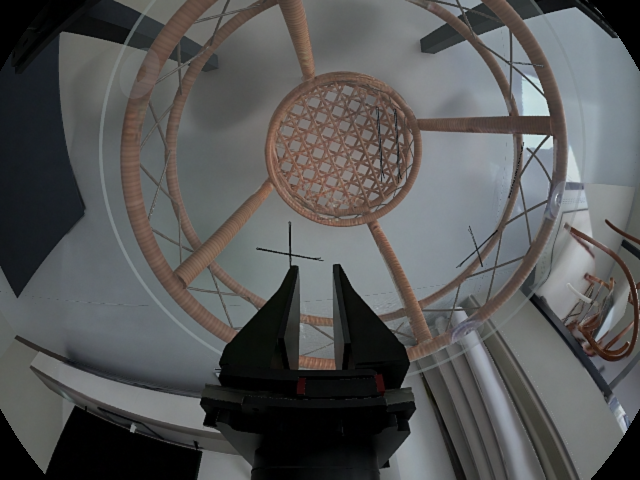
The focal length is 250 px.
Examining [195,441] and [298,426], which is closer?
[298,426]

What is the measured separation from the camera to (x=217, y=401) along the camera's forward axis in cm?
7.3

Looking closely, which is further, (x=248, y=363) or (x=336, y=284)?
(x=336, y=284)

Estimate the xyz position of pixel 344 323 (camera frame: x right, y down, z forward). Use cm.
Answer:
(1.1, 3.7, 10.6)

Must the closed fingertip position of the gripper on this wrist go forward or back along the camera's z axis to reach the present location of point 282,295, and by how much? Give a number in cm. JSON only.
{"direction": "back", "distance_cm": 3.5}

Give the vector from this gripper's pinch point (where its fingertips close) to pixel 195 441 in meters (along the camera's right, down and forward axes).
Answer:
(-0.612, 0.966, 0.673)

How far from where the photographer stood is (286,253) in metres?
0.205

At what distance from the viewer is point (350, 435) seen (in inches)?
2.75

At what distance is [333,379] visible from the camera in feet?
0.265

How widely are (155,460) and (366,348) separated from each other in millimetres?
1459

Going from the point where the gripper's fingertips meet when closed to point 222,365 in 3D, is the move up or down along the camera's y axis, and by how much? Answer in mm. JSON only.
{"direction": "down", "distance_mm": 22}

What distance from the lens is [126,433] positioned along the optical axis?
2.540 ft

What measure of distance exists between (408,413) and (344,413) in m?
0.025

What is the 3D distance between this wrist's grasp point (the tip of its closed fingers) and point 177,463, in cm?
135.0

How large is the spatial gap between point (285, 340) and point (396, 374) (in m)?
0.049

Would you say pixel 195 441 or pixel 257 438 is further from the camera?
pixel 195 441

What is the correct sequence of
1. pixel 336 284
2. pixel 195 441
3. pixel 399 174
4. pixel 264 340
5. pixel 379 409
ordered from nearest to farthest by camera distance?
pixel 379 409, pixel 264 340, pixel 336 284, pixel 399 174, pixel 195 441

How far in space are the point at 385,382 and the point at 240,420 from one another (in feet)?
0.196

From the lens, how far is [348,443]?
0.073m

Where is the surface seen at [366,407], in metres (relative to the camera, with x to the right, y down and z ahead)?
(0.015, 0.055, 0.068)

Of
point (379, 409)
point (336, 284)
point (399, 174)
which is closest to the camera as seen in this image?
point (379, 409)

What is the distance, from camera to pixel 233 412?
7.2cm

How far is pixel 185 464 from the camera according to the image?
27.79 inches

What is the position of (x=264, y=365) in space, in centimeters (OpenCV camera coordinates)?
(-2.1, 4.8, 8.5)

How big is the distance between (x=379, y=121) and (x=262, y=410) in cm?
18.1

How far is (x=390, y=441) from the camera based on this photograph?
7.4 centimetres

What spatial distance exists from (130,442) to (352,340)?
1598 mm
